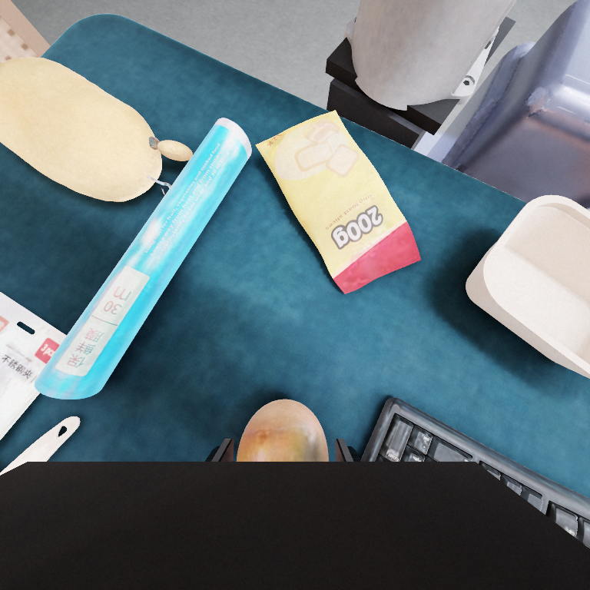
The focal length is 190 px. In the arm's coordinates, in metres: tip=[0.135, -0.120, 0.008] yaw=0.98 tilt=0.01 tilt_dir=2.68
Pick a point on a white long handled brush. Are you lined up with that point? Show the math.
White long handled brush: at (34, 452)
Spot straight below the gripper: (286, 430)
Error right in the picture ~ -0.233 m
Error up in the picture ~ -0.012 m
Picture right, in the arm's axes = (cos(yaw), sin(yaw)) = (cos(0.98), sin(0.98)) = (0.557, 0.830)
Picture up, in the arm's axes = (-sin(yaw), cos(yaw)) = (-0.830, 0.557)
Move = error right * picture right + error up * picture up = -0.233 * (0.557, 0.830) + (-0.012) * (-0.830, 0.557) = (-0.120, -0.200) m
Goal = tip + move = (0.135, -0.120) + (-0.120, -0.200) = (0.015, -0.320) m
Length of the move = sqrt((-0.120)**2 + (-0.200)**2) = 0.233 m
Lined up (within 0.02 m)? 0.233 >= 0.02, so no
